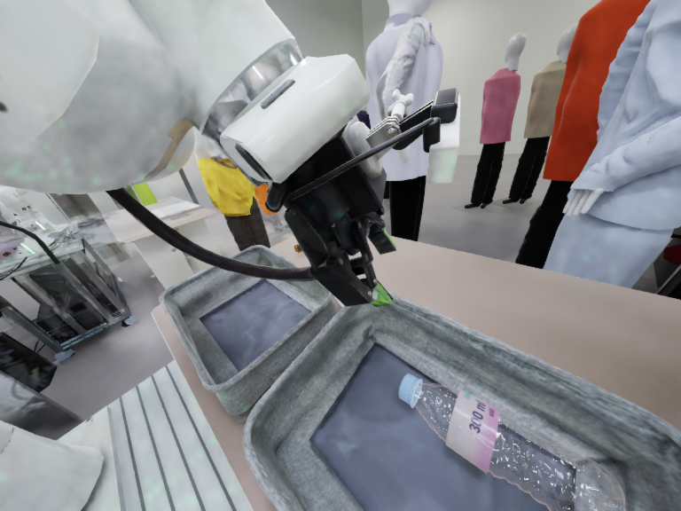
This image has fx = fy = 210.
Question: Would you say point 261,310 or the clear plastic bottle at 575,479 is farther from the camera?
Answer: Point 261,310

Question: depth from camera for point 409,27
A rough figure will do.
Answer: 63 centimeters

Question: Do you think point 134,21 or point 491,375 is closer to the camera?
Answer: Point 134,21

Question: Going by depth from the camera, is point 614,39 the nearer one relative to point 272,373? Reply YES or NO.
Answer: NO

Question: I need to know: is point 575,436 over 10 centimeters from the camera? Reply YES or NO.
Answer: YES

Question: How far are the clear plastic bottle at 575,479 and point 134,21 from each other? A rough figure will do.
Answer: 39 centimeters

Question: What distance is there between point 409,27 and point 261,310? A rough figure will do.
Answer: 90 centimeters

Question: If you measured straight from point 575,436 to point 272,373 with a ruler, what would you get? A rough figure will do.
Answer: 34 centimeters

